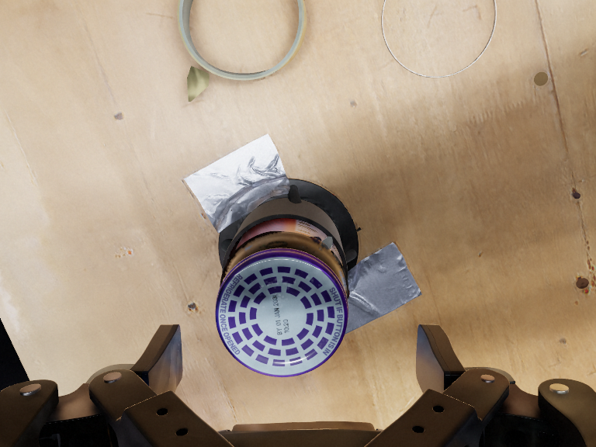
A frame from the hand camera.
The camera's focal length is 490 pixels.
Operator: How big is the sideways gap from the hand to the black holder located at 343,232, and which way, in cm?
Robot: right: 3.3 cm
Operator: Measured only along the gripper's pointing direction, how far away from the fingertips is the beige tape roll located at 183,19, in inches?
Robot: 6.4 in
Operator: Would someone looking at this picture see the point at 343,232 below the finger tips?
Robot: no
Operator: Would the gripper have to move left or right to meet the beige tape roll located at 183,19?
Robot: left
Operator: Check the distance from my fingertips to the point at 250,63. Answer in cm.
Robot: 22.4 cm
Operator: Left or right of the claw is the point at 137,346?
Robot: left
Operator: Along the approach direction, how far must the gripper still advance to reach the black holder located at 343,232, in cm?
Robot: 17.9 cm
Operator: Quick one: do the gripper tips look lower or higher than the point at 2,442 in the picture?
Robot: higher
